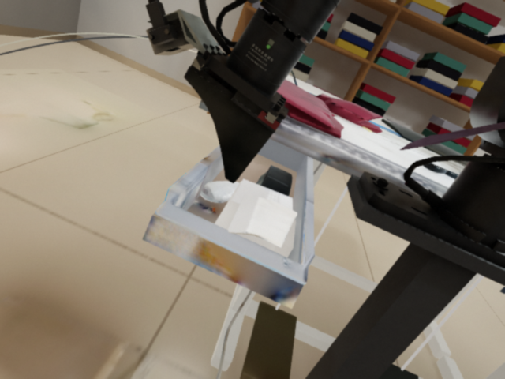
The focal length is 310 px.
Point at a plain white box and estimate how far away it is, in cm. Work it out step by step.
Pixel: (256, 220)
Edge pixels: (236, 212), (290, 228)
Apparent span = √((290 − 236)² + (228 − 212)²) = 56 px
Real span ≈ 4.5 cm
Distance from the camera = focal length × real span ÷ apparent span = 310 × 4.5 ÷ 56 = 24.9 cm
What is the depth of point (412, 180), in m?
0.284
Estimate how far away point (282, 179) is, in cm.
41.0
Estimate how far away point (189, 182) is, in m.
0.262
